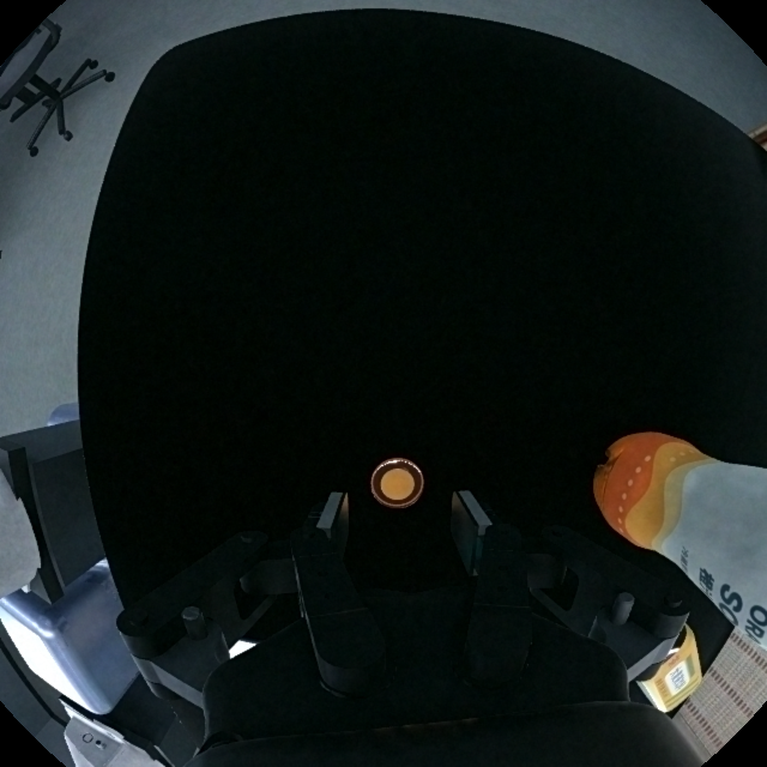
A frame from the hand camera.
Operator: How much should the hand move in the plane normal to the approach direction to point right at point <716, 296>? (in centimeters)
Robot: right by 25.9 cm and up by 12.5 cm
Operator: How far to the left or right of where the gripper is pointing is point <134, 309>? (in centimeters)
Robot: left by 17.1 cm
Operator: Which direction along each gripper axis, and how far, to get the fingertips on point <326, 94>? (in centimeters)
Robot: left by 4.6 cm, up by 24.9 cm and forward by 4.4 cm
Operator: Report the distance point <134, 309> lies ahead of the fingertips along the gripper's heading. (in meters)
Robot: 0.045 m
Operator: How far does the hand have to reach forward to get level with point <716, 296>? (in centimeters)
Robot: 4.2 cm
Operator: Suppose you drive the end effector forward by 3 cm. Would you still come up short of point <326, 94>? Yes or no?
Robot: yes
